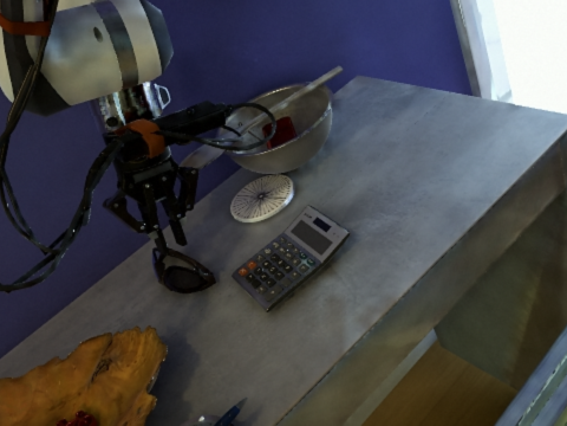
<question>closer one? the spot at (297,324) / the white round disc at (267,192)
1) the white round disc at (267,192)
2) the spot at (297,324)</question>
<answer>2) the spot at (297,324)</answer>
<question>If I'm looking through this camera, how far away is the calculator at (259,273)?
1) 82.9 cm
2) 810.9 cm
3) 177.3 cm
4) 379.1 cm</question>
<answer>1) 82.9 cm</answer>
<question>The black sunglasses at (171,275) and the spot at (247,110): which of them is farther from the lens?
1) the spot at (247,110)
2) the black sunglasses at (171,275)</question>
<answer>1) the spot at (247,110)</answer>
<question>How far away does the spot at (265,255) sit from the point where this was shot?
1) 46.5 cm
2) 13.8 cm
3) 85.4 cm
4) 25.3 cm</question>
<answer>3) 85.4 cm</answer>
